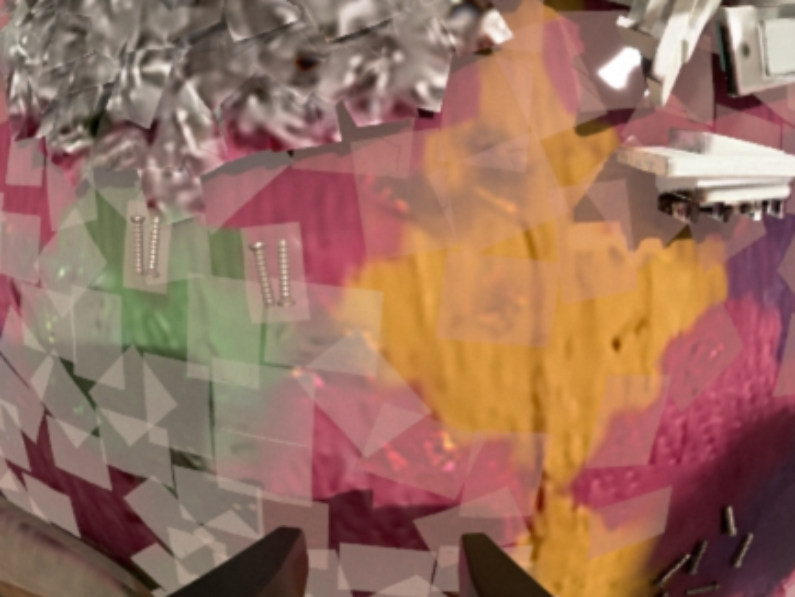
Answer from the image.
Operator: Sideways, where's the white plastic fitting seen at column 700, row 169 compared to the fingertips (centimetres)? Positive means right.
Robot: 6.6
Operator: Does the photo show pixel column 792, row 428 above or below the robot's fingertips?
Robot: Above.
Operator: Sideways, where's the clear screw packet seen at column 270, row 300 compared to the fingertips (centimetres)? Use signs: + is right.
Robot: -2.8
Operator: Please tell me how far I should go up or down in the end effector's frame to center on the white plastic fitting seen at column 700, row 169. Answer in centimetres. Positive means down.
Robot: -7.0
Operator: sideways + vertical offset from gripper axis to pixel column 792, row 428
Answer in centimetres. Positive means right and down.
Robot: 14.0, 1.1
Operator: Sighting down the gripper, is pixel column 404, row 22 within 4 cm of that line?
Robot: No.
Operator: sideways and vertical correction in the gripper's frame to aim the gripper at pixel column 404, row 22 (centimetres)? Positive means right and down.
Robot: 0.3, -10.4
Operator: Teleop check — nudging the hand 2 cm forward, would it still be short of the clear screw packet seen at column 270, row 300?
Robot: Yes.
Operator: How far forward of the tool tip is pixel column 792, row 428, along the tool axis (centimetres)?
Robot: 4.2
